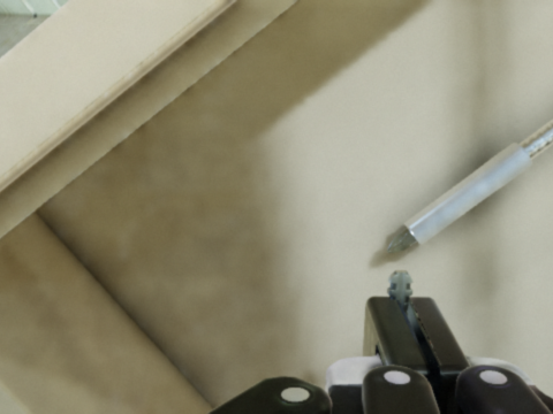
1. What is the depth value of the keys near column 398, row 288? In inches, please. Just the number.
6.4
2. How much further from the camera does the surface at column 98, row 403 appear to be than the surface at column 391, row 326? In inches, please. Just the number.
2.7
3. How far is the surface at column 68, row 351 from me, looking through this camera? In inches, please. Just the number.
8.7
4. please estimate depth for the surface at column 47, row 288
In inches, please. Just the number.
9.3
